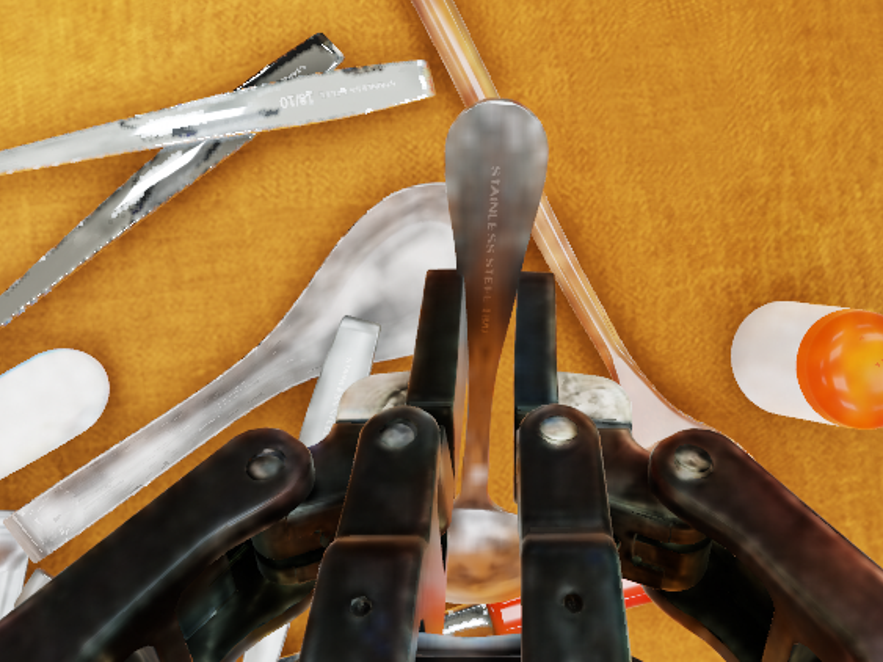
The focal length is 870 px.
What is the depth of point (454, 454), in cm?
14.0
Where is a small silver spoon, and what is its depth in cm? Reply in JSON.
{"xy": [494, 137], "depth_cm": 14.7}
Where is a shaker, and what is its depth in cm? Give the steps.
Location: (789, 347)
Edges: (816, 421), (837, 307)
Apparent size = √((837 − 816)² + (421 − 307)²) = 116 px
Actual size ≈ 3.0 cm
Depth = focal length × actual size ÷ apparent size = 870 × 3.0 ÷ 116 = 22.5 cm
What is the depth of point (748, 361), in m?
0.245
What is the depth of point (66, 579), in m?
0.105
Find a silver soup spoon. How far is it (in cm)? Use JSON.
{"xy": [366, 280], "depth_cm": 25.1}
